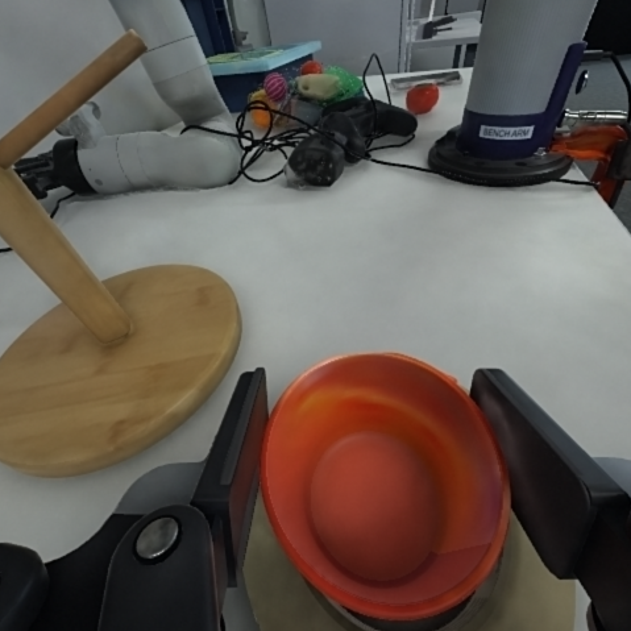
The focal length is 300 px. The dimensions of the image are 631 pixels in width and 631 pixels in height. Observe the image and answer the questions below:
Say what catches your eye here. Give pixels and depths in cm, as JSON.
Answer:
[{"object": "red toy tomato", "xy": [415, 102], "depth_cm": 52.7}, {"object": "red orange cup", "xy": [428, 522], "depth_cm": 10.3}, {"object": "wooden mug tree", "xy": [152, 327], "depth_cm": 20.7}]

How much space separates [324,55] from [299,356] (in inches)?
47.46

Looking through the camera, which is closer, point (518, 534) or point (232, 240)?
point (518, 534)

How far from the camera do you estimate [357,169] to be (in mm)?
400

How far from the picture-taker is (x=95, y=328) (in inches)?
7.44

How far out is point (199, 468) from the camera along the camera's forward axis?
0.191ft

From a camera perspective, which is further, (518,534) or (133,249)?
(133,249)

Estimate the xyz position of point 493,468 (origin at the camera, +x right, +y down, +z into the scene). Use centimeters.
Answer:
(4.1, 3.5, 7.3)

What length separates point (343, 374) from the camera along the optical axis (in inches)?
3.96

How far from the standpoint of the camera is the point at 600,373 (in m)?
0.169

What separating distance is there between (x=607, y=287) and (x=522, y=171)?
17.1cm

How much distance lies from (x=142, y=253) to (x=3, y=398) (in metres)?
0.170

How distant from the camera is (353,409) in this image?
11.5 cm

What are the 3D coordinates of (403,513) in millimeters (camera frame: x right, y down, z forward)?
(29, 64, 105)

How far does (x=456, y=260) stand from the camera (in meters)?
0.247

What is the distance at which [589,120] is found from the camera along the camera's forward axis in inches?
11.37

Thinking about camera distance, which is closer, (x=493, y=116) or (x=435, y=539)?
(x=435, y=539)

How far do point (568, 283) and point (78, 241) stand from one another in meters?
0.474
